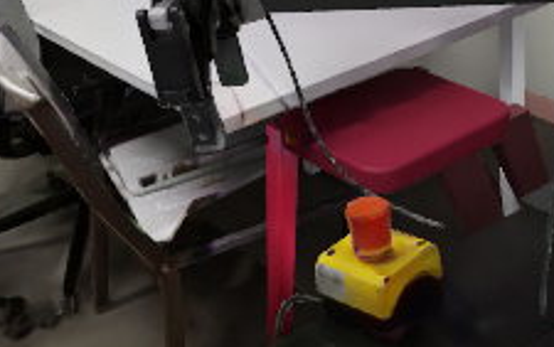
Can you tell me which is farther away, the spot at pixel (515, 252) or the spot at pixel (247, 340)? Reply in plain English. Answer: It would be the spot at pixel (247, 340).
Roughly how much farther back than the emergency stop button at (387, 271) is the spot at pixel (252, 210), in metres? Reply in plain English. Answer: Looks like 1.89 meters.
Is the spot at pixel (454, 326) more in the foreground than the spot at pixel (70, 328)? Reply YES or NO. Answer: YES
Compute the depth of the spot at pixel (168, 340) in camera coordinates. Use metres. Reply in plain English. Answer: It's 1.82 meters away.
